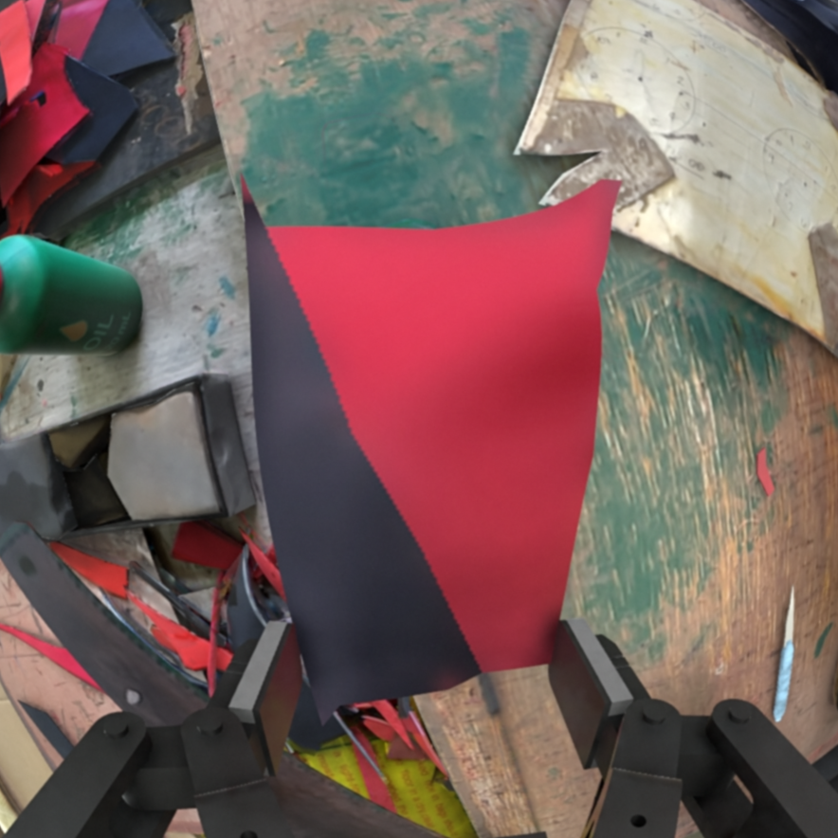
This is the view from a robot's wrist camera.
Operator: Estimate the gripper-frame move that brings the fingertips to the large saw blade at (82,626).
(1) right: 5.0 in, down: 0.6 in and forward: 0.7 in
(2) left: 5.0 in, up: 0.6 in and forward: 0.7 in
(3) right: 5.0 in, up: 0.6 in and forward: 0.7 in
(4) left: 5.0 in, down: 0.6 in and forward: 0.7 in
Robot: 4
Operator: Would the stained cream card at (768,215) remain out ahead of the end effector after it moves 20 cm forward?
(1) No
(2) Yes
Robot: 1
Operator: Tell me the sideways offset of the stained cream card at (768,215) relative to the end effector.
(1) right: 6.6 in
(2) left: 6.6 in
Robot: 1
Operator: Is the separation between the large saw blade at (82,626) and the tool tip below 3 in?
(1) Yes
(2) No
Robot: 2
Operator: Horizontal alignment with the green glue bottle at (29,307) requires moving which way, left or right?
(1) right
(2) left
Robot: 2
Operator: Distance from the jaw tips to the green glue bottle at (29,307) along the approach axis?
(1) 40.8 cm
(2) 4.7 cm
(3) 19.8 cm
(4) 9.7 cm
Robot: 2
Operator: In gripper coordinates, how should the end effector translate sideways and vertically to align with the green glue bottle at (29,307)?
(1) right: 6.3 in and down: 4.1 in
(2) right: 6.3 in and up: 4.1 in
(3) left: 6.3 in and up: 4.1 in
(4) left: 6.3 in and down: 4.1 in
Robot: 3
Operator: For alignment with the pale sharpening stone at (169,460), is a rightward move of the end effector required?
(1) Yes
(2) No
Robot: 2
